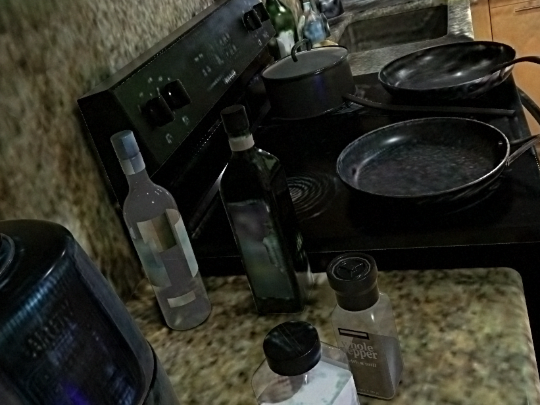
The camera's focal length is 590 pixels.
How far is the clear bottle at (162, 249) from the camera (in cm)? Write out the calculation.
Real size ≈ 7.3 cm
Edge pixels: (140, 258), (188, 239)
Size in pixels = √((188 - 140)² + (258 - 239)²) = 52 px
Depth = focal length × real size / size in pixels = 590 × 7.3 / 52 = 82.8 cm
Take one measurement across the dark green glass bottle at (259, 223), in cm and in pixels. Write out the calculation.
Real size ≈ 9.6 cm
Edge pixels: (232, 231), (295, 214)
Size in pixels = √((295 - 232)² + (231 - 214)²) = 65 px
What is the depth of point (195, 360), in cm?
80.7
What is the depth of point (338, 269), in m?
0.640
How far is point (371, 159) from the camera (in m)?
1.067
